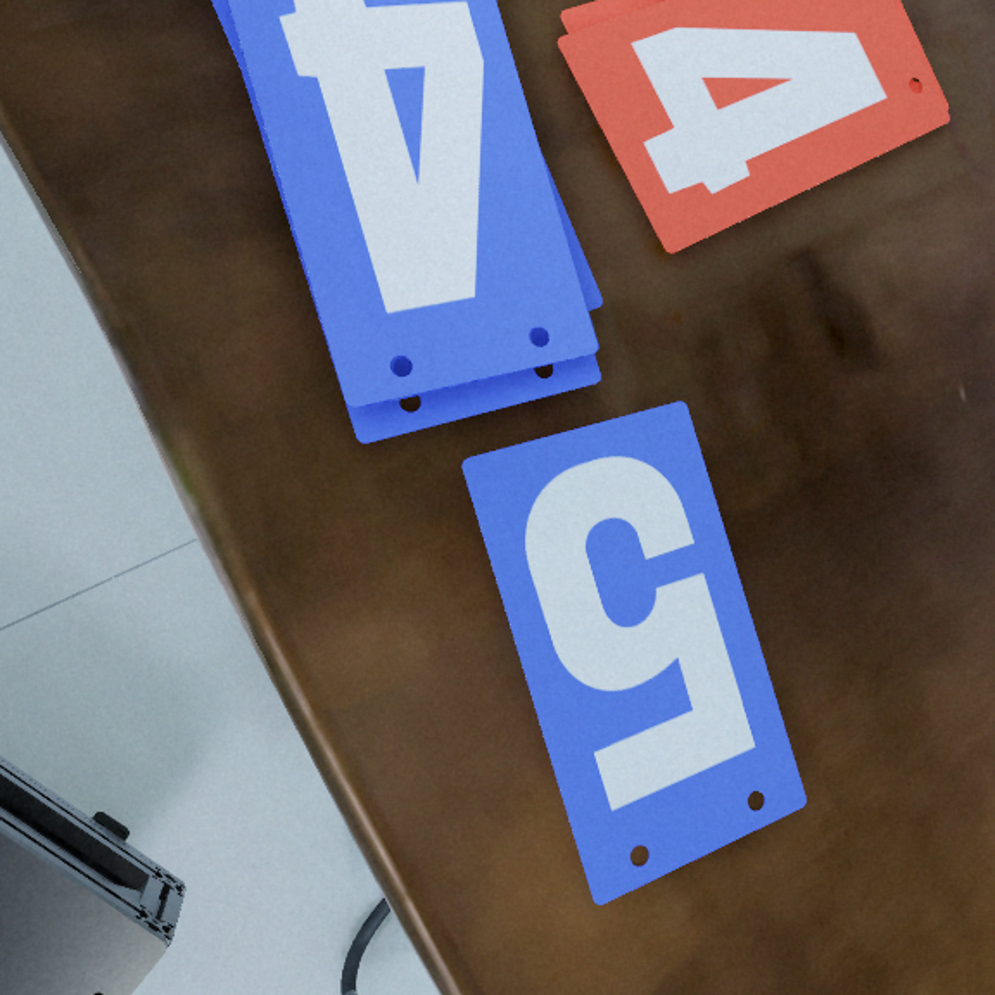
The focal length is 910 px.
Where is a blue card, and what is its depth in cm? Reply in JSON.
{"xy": [653, 724], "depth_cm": 28.6}
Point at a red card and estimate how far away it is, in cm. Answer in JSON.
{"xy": [695, 139], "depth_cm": 31.2}
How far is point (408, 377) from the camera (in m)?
0.262
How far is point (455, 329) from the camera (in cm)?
26.9
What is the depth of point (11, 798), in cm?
86.1
